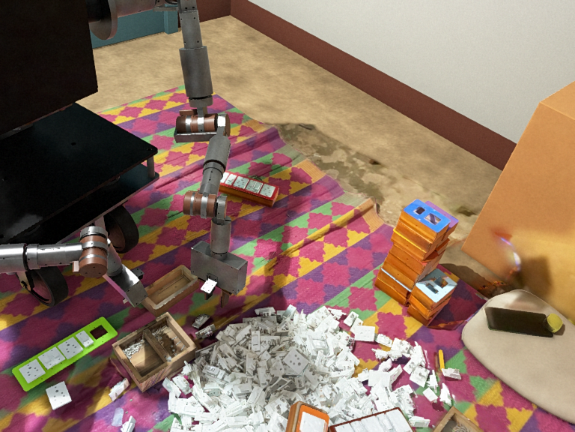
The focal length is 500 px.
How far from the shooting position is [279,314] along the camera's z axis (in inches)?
56.53

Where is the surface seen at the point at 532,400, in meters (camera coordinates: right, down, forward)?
(0.664, 0.497, 1.343)

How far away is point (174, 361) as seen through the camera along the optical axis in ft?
4.112

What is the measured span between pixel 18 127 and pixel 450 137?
5.977 feet

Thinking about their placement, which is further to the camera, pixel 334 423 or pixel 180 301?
pixel 180 301

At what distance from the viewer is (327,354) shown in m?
1.356

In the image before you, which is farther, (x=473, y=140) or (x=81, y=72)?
(x=473, y=140)

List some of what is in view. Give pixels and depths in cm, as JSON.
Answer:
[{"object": "green panel", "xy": [28, 373], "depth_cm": 120.5}, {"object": "stacked orange box", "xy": [425, 246], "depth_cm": 137.9}, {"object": "beige oval mat", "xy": [514, 354], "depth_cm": 142.0}, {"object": "divided wooden box", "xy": [151, 366], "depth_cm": 127.7}, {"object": "empty wooden box", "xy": [182, 283], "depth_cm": 149.0}]

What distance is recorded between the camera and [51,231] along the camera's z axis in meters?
1.200

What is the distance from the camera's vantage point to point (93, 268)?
1.024m

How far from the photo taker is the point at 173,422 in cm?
117.2

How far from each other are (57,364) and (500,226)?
1361 mm

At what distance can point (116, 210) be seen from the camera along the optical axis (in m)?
1.421

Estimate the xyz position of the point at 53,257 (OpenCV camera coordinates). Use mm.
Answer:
(-480, 85, 1019)

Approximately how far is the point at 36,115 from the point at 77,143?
0.763 ft

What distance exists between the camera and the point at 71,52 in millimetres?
1085

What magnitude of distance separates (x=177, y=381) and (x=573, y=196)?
3.914 ft

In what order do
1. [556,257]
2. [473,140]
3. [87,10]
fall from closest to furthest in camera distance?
[87,10] → [556,257] → [473,140]
